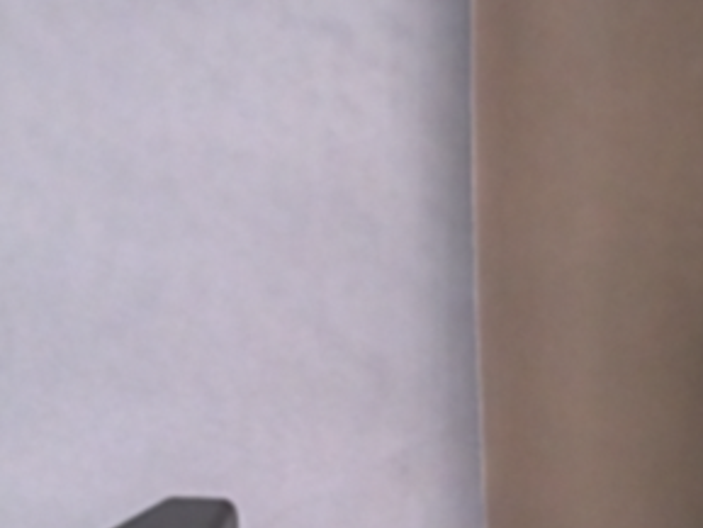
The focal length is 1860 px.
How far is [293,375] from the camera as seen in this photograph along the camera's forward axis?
0.155m

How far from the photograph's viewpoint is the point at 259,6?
14.6cm

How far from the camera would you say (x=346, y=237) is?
0.495 ft

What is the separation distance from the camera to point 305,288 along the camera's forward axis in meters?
0.153

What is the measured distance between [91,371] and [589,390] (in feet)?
0.146

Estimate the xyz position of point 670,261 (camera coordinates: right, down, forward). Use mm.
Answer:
(23, 0, 131)

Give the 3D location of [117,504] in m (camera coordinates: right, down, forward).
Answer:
(-0.020, 0.020, 0.160)

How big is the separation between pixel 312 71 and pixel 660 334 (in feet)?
0.116

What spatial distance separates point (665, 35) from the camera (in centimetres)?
12.6

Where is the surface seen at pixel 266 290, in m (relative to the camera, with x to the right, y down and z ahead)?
(-0.007, 0.002, 0.153)

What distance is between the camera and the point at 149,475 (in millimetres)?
159

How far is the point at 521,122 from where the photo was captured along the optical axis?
5.15 inches

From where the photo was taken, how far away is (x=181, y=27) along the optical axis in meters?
0.147

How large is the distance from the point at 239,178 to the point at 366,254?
1.2 centimetres

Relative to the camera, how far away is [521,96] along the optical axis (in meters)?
0.130
